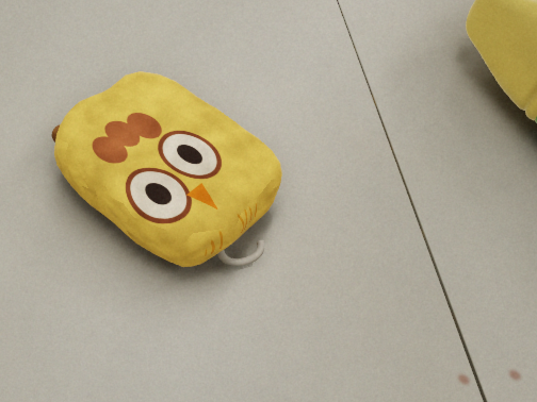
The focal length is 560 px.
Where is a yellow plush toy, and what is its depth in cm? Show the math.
Position in the image: (197, 178)
Endpoints: (76, 103), (249, 228)
Size in the image = √((249 - 76)² + (228 - 103)²) = 213 px
Actual size ≈ 10.4 cm
Depth = focal length · actual size / size in the image = 560 · 10.4 / 213 = 27.3 cm
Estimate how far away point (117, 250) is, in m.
0.280
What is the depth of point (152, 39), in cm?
35.7
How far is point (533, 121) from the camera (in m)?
0.337
